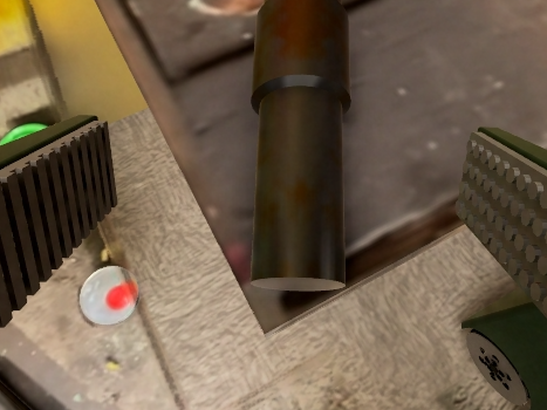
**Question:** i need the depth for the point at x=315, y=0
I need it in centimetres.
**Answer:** 14.1 centimetres

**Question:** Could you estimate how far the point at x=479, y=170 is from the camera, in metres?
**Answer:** 0.098 metres

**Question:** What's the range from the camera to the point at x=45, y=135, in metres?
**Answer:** 0.087 metres

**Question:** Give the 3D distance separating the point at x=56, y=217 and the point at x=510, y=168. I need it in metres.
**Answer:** 0.088 metres

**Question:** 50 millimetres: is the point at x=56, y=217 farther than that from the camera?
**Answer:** yes

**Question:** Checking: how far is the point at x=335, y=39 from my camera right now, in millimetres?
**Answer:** 140 millimetres

